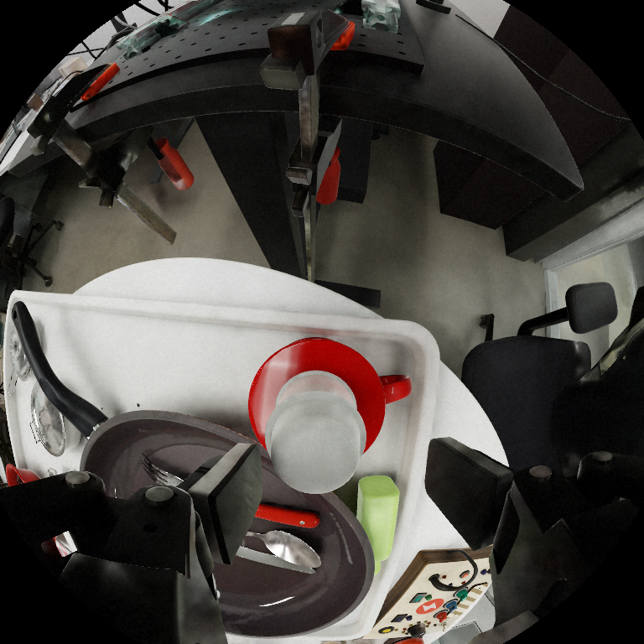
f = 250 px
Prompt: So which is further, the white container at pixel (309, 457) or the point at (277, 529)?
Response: The point at (277, 529)

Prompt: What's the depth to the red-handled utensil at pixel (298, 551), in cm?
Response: Around 18.0 centimeters

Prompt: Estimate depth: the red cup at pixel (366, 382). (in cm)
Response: Around 14.2 centimeters

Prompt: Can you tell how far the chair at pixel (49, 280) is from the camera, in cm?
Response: Around 91.6 centimeters

